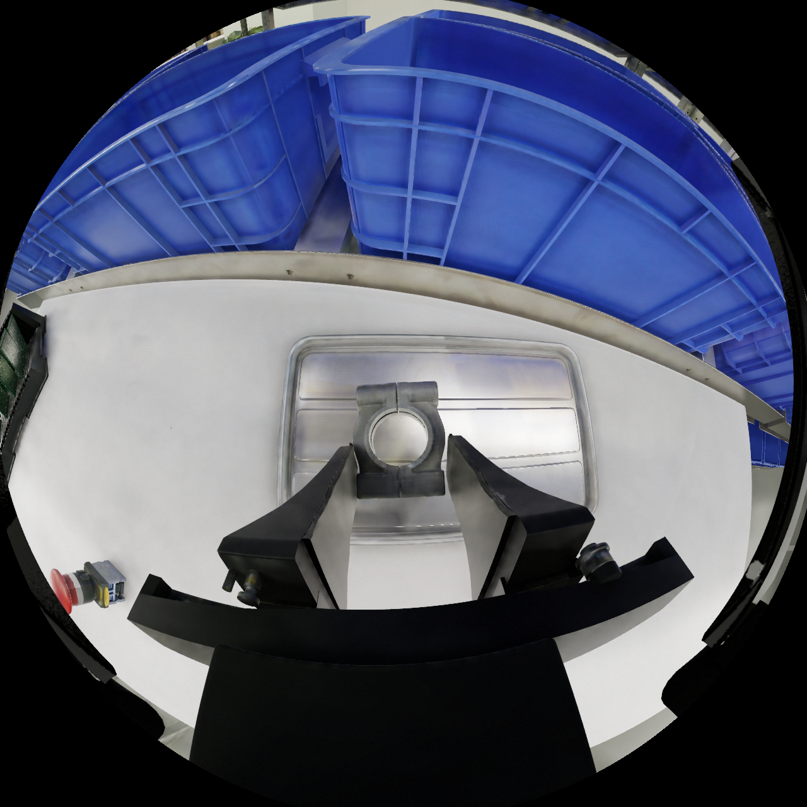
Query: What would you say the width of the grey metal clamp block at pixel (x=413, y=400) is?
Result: 40 millimetres or so.
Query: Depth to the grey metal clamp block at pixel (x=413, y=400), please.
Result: The depth is 126 millimetres.
